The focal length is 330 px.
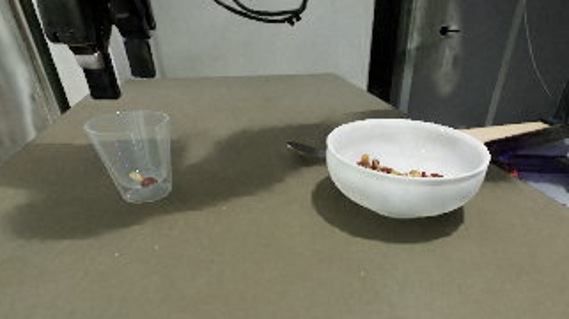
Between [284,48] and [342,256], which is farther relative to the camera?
[284,48]

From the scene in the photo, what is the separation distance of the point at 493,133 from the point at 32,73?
1.03 m

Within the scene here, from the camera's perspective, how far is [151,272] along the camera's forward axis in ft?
0.92

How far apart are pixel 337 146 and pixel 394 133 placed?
0.08m

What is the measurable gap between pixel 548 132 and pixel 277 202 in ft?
2.06

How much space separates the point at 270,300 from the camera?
0.24m

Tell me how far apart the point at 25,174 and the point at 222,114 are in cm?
31.8

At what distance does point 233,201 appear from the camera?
378 millimetres

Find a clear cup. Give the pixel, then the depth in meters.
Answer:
(126, 146), 0.342 meters

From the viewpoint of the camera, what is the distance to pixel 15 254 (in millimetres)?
312

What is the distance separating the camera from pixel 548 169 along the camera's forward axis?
52.8 cm

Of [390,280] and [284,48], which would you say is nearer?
[390,280]

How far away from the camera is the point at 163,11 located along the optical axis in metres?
1.52

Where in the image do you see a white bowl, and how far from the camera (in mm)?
(459, 179), 263 mm

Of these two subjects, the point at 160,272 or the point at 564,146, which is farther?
the point at 564,146

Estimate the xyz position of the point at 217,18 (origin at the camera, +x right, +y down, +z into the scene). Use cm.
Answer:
(-26.9, -59.3, 155.8)

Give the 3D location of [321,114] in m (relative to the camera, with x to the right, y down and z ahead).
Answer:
(0.080, -0.087, 0.674)

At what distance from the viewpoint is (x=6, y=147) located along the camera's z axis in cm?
85.8

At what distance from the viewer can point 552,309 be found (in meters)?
0.21
